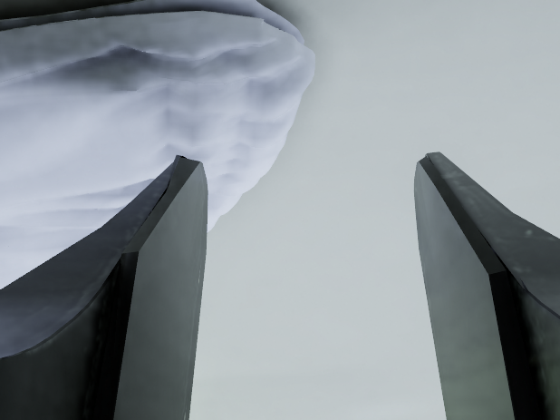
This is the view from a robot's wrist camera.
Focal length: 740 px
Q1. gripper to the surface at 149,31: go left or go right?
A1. left

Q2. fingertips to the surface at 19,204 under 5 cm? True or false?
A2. False

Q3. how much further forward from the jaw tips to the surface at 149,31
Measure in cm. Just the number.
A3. 2.0

